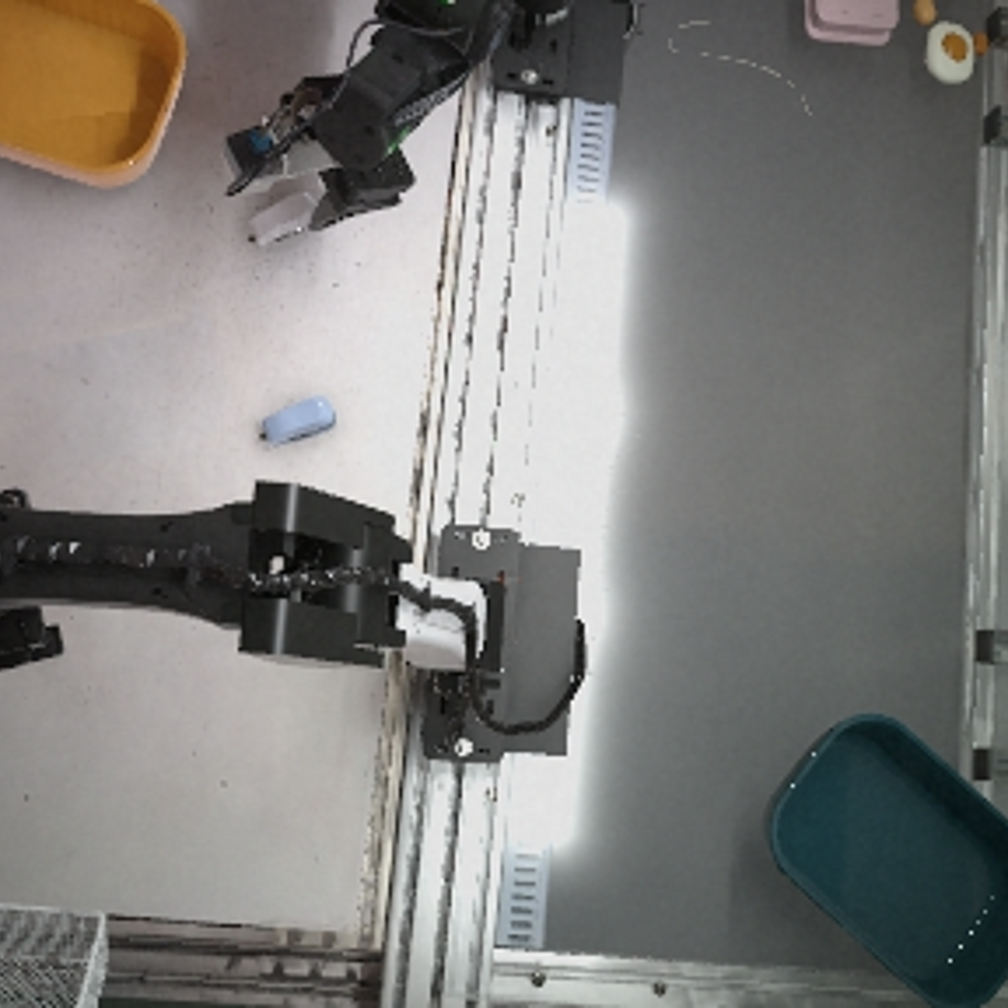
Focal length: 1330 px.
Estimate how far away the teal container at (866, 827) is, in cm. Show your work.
Real span ≈ 16.7 cm
Opposite edges: (847, 931), (976, 789)
Apparent span = √((976 - 847)² + (931 - 789)²) = 192 px
Distance = focal length · real span / apparent span = 1330 · 16.7 / 192 = 115.7 cm
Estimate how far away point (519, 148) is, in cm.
124.7
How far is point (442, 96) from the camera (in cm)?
93.2
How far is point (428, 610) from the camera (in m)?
0.827
